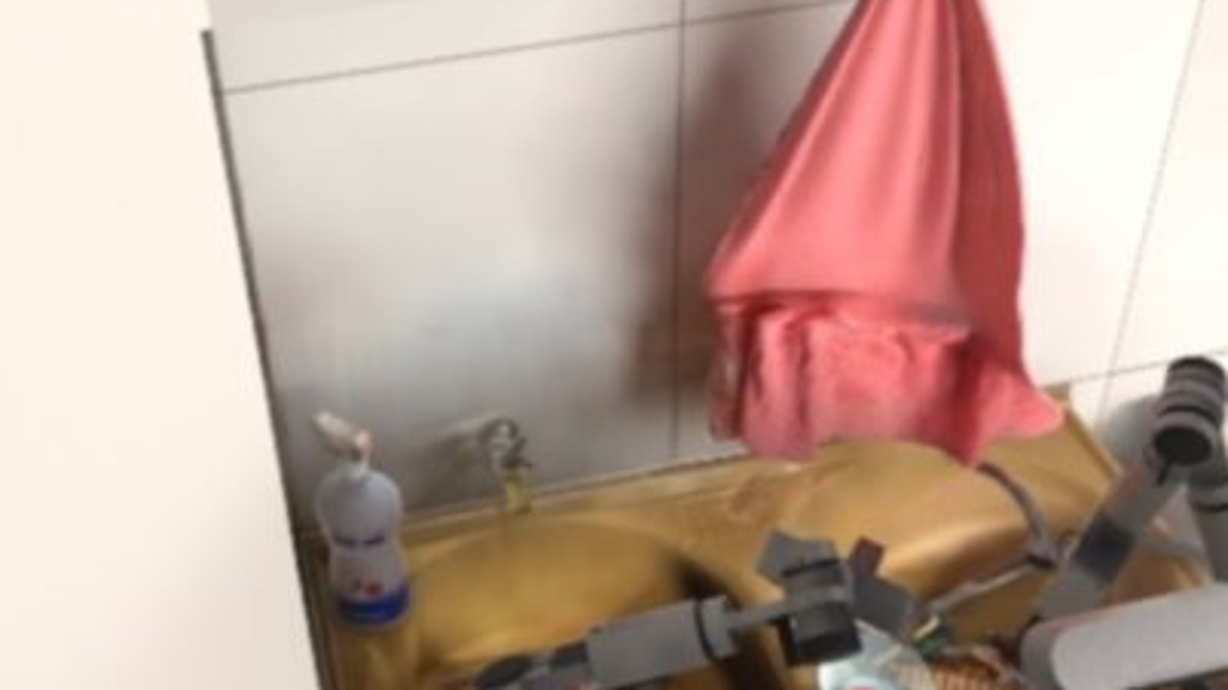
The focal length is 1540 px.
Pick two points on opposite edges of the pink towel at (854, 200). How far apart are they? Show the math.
True span ≈ 26.6 cm
Edge pixels: (733, 220), (1023, 173)
Span in the image = √((1023 − 733)² + (220 − 173)²) = 294 px
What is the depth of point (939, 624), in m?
1.832
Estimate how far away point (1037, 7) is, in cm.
158.3
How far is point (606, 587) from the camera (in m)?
1.836
